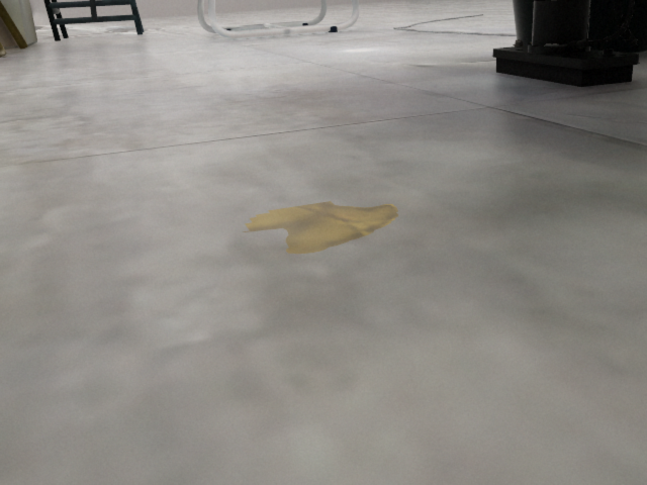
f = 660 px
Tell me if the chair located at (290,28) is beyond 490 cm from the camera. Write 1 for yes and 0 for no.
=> 0
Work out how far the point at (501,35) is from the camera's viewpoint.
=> 145.4 cm.
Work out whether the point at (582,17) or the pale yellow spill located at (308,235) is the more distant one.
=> The point at (582,17).
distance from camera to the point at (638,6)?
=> 92.6 cm.
